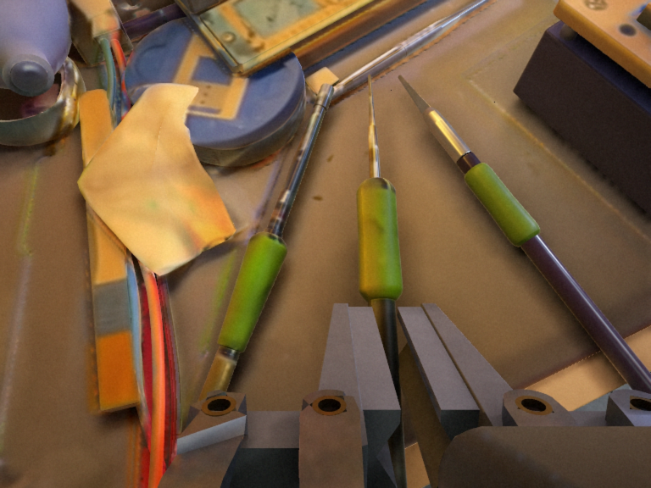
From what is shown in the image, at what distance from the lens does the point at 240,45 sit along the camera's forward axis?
0.608 feet

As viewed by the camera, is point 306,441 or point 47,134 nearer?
point 306,441

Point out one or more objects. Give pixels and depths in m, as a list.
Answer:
- pale yellow wipe (174, 204): 0.166 m
- orange cable (158, 430): 0.134 m
- flat orange bar (104, 290): 0.160 m
- greenish-grey ring (23, 135): 0.185 m

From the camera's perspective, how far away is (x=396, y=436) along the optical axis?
131 mm

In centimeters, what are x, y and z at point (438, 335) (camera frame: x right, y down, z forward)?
(3.0, 2.4, 12.0)

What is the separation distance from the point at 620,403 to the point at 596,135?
12.7 cm

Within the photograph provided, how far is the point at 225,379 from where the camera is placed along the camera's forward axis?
0.148 m

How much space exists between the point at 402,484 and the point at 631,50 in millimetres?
150

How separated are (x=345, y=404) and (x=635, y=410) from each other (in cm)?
5.0

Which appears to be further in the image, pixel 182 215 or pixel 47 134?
pixel 47 134

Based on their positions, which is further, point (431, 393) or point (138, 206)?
point (138, 206)

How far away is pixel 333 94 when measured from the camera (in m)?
0.196

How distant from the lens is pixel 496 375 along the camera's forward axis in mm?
99

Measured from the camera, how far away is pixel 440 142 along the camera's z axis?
18.4cm

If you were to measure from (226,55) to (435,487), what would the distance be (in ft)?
0.558

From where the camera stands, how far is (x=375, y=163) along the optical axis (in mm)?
164

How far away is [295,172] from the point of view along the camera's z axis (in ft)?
0.567

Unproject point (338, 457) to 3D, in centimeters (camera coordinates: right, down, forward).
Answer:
(0.2, 3.1, 6.6)
